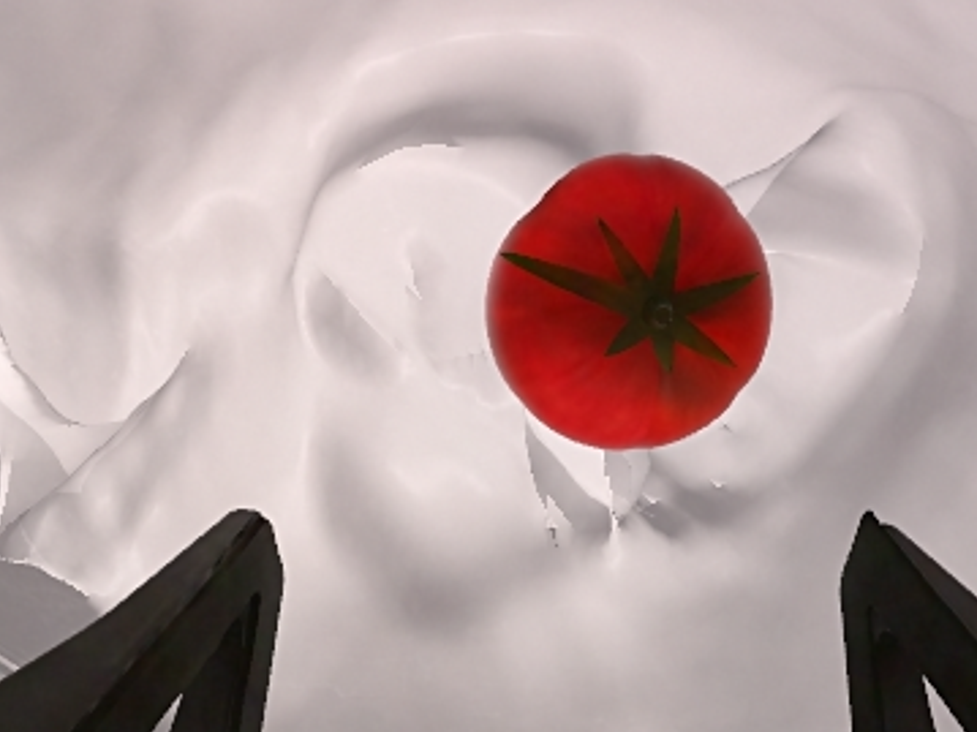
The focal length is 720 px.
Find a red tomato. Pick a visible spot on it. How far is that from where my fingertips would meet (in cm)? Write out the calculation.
Where the fingertips would meet: pixel (561, 564), depth: about 9.8 cm
Red tomato: pixel (602, 338), depth: about 16.7 cm
Forward = object depth - fingertip depth = 16.7 - 9.8 = 6.9 cm
Right of the fingertips: about 0.8 cm
Down from the fingertips: about -2.6 cm
Straight-line distance = sqrt(forward^2 + right^2 + down^2) = sqrt(6.9^2 + 0.8^2 + (-2.6)^2) = 7.4 cm
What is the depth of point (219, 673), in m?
0.08
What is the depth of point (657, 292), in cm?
16.9
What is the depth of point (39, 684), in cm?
4.9
